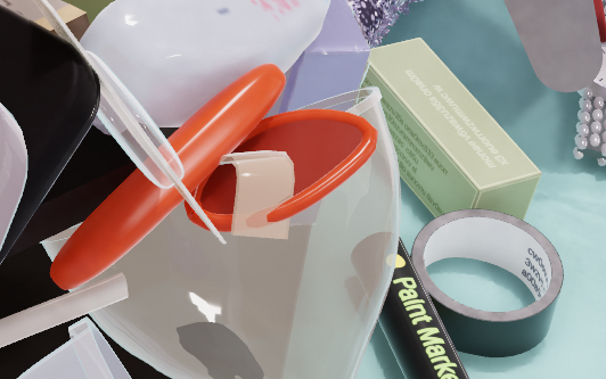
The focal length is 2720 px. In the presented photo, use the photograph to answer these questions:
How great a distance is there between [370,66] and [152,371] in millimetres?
127

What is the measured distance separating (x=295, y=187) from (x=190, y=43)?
0.123ft

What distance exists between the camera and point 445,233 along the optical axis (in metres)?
0.69

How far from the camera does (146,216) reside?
1.822ft

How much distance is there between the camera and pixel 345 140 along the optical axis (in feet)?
1.89

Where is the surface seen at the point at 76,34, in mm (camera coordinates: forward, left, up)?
(593, 49, 34)

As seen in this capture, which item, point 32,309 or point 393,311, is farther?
point 393,311

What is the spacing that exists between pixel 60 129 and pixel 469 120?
0.786ft

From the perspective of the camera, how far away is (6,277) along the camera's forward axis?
64.6 centimetres

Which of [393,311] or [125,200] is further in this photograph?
[393,311]

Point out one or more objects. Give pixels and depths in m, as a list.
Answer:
- dark ring (500, 336): 0.674 m

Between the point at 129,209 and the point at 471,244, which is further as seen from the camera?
the point at 471,244

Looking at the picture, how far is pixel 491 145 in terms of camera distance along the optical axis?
70.8 cm

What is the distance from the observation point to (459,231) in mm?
697

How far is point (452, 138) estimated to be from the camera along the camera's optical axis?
70.7 cm

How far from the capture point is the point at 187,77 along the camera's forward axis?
22.53 inches

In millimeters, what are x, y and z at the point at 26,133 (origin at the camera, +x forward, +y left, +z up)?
(491, 50, 10)

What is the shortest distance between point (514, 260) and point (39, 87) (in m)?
0.23
